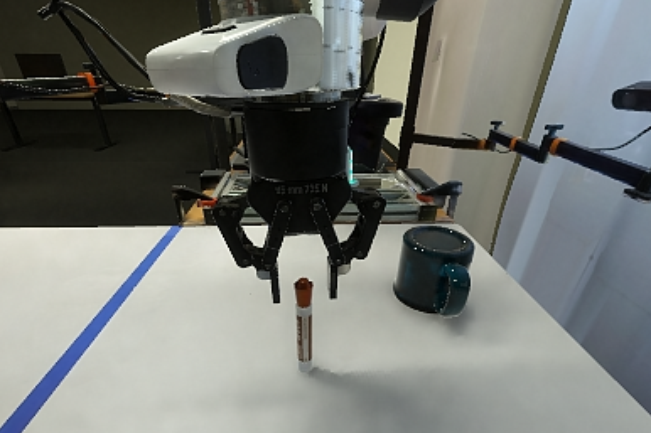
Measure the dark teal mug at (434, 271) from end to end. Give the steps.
True size ≈ 12.9 cm
Edges: (426, 312), (443, 227)
Apparent size = √((443 - 426)² + (312 - 227)²) = 87 px
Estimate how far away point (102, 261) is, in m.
0.559
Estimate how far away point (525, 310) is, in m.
0.453
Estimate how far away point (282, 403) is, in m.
0.325
